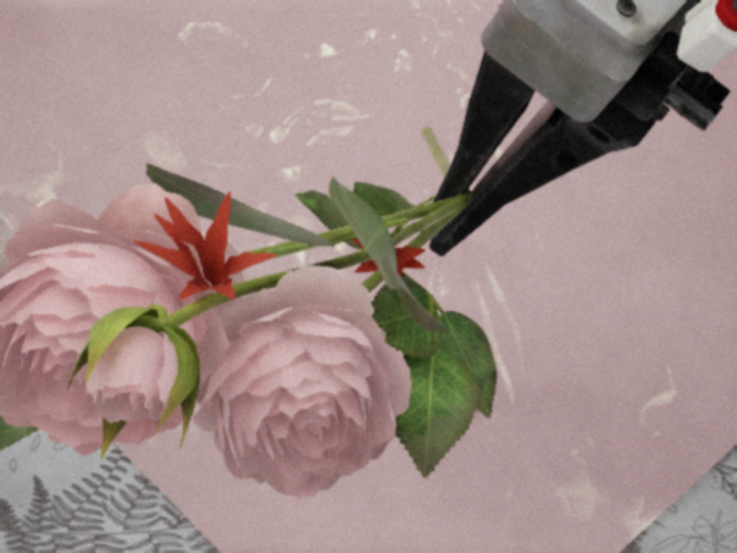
Measured in 3D, the distance from the surface at (215, 154) to the surface at (635, 426) is 257 millimeters.
In camera coordinates, the pink rose stem @ (323, 369) has a depth of 516 millimeters.
The surface at (553, 301) has a depth from the camera of 1044 millimeters.
